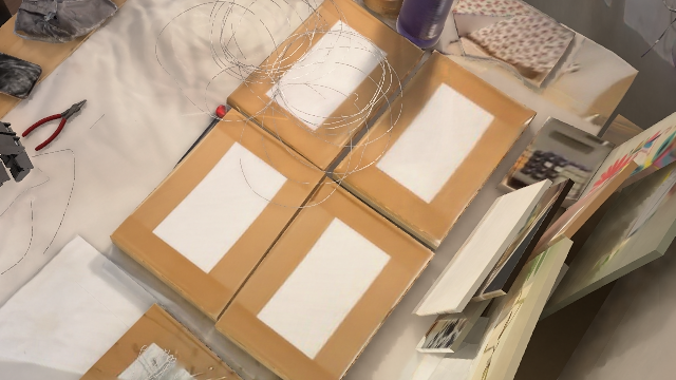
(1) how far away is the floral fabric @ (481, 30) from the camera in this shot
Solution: 166 centimetres
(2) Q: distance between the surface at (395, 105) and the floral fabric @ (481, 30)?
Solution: 28 centimetres
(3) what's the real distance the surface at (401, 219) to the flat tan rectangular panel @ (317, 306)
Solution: 23 centimetres
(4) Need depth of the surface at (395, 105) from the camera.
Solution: 154 centimetres
